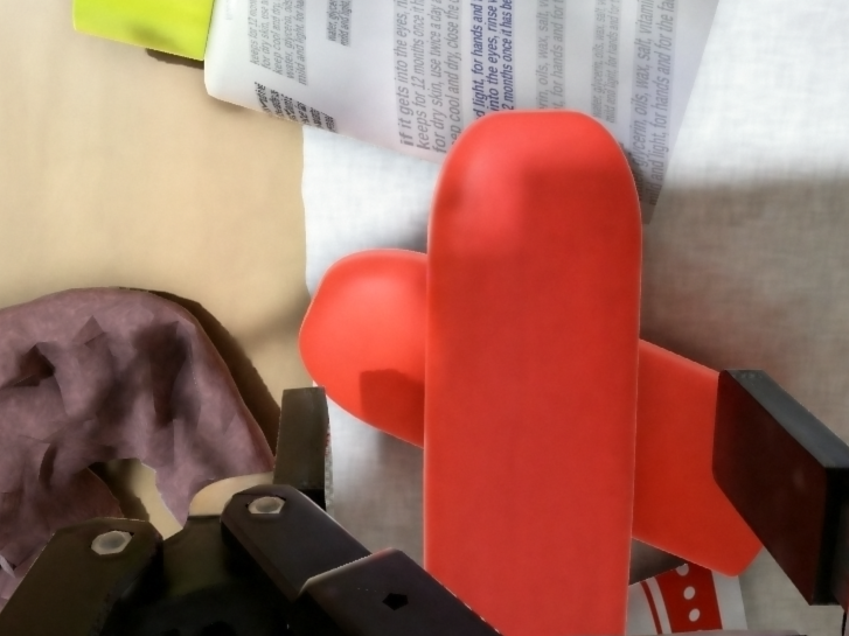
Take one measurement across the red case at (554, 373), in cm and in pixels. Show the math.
Real span ≈ 3.9 cm
Endpoints: (425, 371), (637, 375)
Span in the image = √((637 - 425)² + (375 - 371)²) = 212 px
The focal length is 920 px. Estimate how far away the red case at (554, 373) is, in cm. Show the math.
Distance = focal length · real span / span in the image = 920 · 3.9 / 212 = 16.9 cm
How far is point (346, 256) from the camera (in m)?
0.20
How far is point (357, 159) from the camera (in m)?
0.20
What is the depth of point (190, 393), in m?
0.20
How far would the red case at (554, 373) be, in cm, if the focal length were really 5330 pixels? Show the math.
Distance = focal length · real span / span in the image = 5330 · 3.9 / 212 = 98.1 cm
